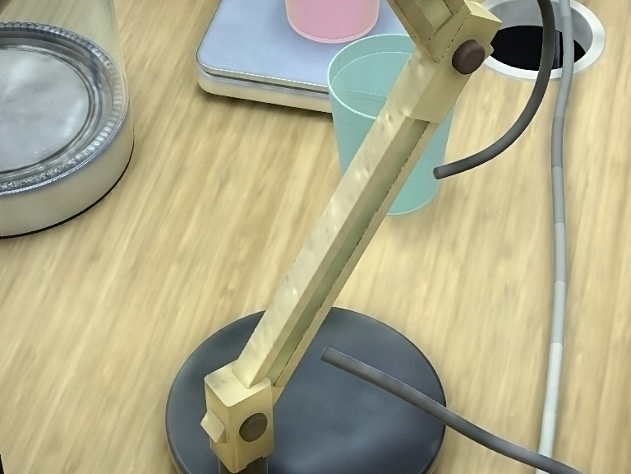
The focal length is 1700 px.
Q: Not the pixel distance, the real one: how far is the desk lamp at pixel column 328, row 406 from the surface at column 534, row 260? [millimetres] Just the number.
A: 167
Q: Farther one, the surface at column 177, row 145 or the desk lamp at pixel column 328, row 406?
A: surface at column 177, row 145
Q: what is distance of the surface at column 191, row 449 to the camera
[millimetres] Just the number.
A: 858
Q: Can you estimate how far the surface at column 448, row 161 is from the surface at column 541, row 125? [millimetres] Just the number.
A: 67
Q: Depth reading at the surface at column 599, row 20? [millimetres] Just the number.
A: 1118
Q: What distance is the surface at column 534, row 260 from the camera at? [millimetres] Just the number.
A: 967
